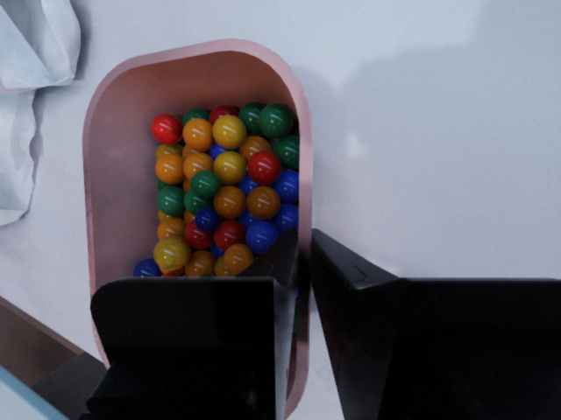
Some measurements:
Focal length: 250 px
Any idea how far the orange bead at x=200, y=142 is from the yellow bead at x=229, y=136? Round it. Say it as you would aloud.
Two centimetres.
Checking: how far is the orange bead at x=200, y=142 from my camera right now? Round it. Say it as you would aloud.
Thirteen centimetres.
Where along the depth axis is the green bead at x=166, y=206, counting from the camera? Round it. Say it as you would aloud.
Fourteen centimetres.
What is the true 3D distance from the red bead at x=167, y=132 to the spot at x=104, y=213? Round it. Say it as you would aloud.
Six centimetres.
Are the camera and the spot at x=248, y=73 less than 20 centimetres apart? Write 1 for yes and 0 for no.
1
i need the depth for the red bead at x=167, y=132
Round it. Say it as you would aloud.
Fourteen centimetres.
Depth of the yellow bead at x=229, y=136 from the viewer? Round it. Say it as you would aloud.
Twelve centimetres.
